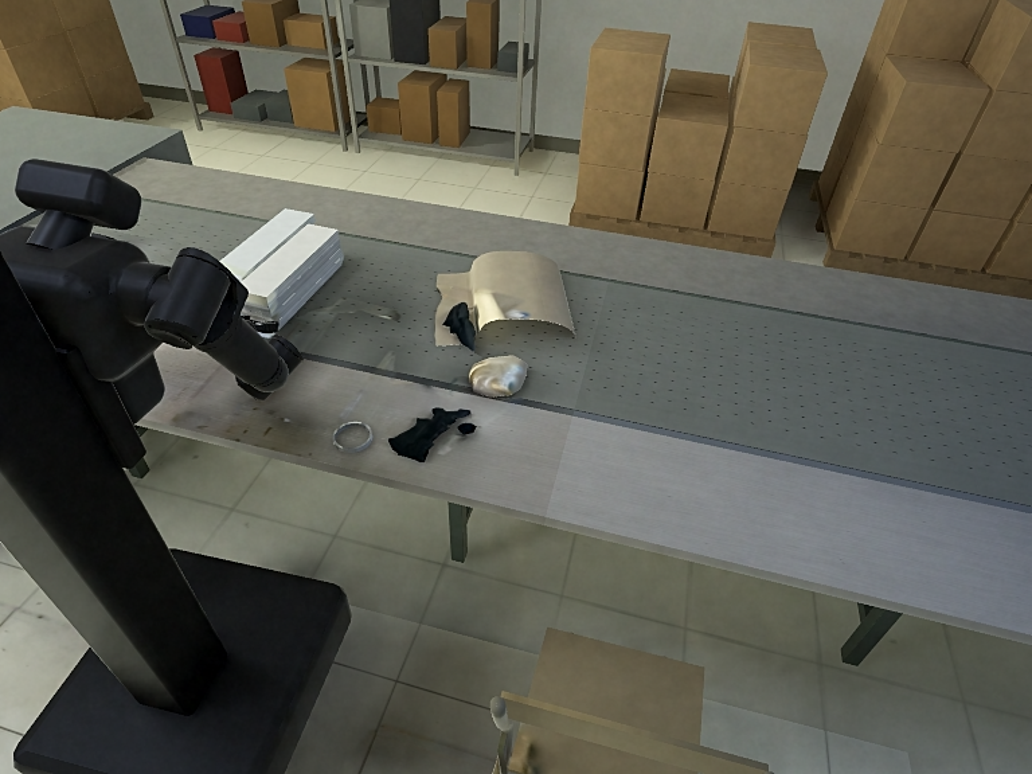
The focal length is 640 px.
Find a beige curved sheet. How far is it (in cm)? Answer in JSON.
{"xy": [489, 298], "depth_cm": 177.5}
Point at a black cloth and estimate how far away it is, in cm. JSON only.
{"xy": [465, 328], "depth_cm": 171.8}
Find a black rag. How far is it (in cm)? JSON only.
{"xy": [422, 441], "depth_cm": 143.0}
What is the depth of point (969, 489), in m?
1.403
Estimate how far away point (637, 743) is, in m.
1.048
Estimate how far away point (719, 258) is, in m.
2.122
